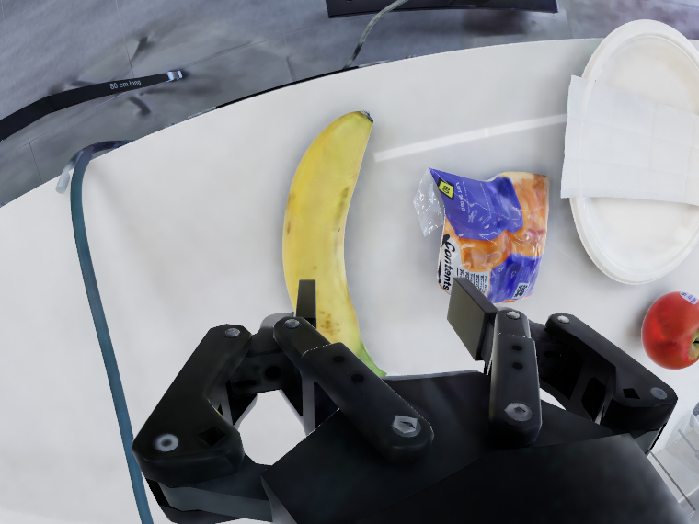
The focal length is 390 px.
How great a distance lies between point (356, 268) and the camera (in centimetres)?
27.3

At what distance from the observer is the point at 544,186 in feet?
0.820

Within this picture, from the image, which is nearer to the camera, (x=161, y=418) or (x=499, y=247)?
(x=161, y=418)

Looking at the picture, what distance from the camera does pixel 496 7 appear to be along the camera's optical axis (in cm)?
81.8

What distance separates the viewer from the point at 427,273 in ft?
0.917

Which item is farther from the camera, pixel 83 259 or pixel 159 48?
pixel 159 48

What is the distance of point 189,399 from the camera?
0.082 metres

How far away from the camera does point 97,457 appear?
0.332 meters

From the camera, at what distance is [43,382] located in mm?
291

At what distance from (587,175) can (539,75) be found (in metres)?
0.079

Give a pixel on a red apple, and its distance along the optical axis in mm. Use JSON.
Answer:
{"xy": [668, 323], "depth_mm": 277}

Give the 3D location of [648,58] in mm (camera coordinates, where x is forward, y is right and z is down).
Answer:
(225, 253, -167)

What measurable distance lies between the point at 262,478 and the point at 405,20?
1.158 metres

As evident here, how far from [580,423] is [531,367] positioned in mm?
20

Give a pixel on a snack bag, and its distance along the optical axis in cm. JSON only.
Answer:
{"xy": [488, 230], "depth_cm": 23.1}

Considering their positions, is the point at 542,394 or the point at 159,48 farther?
the point at 159,48

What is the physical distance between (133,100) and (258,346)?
3.775 feet

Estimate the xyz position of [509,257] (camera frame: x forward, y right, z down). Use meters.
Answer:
(0.235, 0.102, -0.002)

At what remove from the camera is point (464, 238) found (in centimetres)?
23.4
